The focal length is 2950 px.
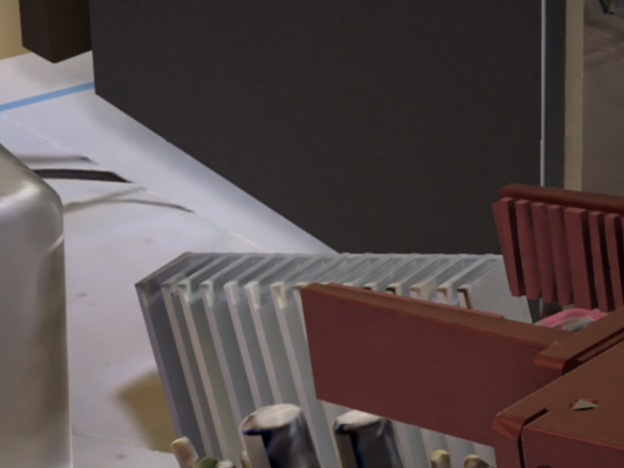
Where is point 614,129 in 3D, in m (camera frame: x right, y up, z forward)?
(0.087, 0.030, 0.846)

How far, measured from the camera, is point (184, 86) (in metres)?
0.849

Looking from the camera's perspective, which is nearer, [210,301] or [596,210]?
[596,210]

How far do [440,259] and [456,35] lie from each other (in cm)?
9.9

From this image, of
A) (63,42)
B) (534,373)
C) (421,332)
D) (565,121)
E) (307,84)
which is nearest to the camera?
(534,373)

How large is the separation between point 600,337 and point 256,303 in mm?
197

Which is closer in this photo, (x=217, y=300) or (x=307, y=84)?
(x=217, y=300)

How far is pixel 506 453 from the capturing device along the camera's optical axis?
443 mm

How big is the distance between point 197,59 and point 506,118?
145 mm

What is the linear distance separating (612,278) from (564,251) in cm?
1.2

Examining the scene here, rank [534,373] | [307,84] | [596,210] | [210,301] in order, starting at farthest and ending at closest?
[307,84]
[210,301]
[596,210]
[534,373]

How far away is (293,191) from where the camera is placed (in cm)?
81.5

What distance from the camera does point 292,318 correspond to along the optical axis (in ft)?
2.168

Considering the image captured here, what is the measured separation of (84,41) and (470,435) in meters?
0.430

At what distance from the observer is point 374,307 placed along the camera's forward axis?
0.526m

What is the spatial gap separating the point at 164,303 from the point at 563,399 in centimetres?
25.7

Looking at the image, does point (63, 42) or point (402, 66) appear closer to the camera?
point (402, 66)

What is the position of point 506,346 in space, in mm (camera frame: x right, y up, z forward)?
(33, -19, 503)

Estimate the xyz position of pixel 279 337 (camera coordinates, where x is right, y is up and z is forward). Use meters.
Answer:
(-0.007, -0.024, 0.669)

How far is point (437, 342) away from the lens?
1.693ft

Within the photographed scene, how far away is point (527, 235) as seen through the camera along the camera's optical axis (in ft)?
1.877

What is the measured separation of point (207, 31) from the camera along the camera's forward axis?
0.829 metres

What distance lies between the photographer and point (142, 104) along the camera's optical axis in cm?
87.3
